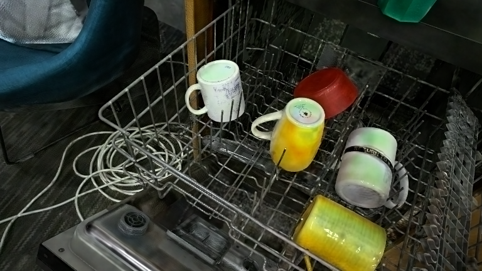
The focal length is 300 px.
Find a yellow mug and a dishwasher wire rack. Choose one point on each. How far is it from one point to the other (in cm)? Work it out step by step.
Yellow mug: at (304, 118), depth ≈ 46.0 cm
Dishwasher wire rack: at (337, 55), depth ≈ 62.5 cm
Difference across the image ≈ 17.8 cm
Depth difference = 62.5 - 46.0 = 16.5 cm
Distance = sqrt(difference across the image^2 + depth difference^2) = sqrt(17.8^2 + 16.5^2) = 24.3 cm
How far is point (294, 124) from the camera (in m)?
0.452
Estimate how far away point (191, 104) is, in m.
0.604
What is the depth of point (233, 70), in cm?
55.1
